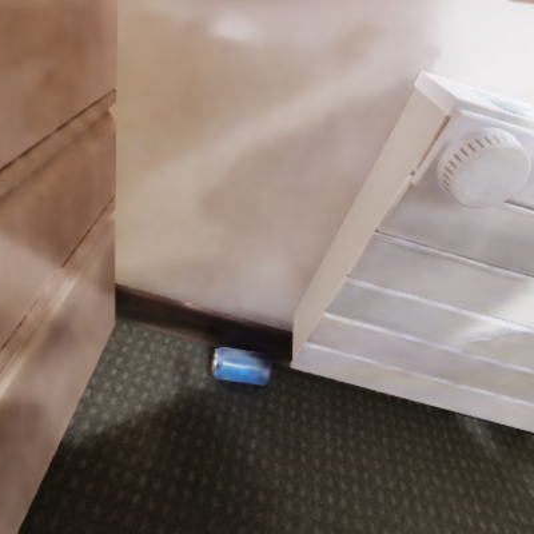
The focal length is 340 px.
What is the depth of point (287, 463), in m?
0.630
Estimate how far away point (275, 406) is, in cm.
70.7
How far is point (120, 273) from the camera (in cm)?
67.9
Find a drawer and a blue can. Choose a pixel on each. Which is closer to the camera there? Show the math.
Drawer: at (15, 439), depth ~ 33.8 cm
Blue can: at (222, 365), depth ~ 68.1 cm
Depths: 33.8 < 68.1
Closer to the camera: drawer
